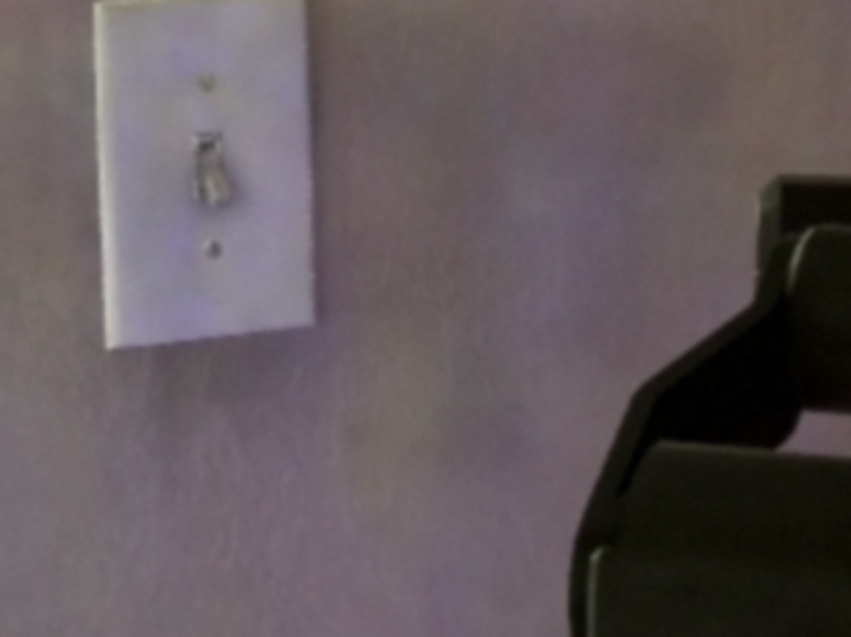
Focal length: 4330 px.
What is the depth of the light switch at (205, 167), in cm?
162.6
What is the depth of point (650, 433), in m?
0.879
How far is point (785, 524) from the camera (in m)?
0.829
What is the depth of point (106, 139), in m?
1.523
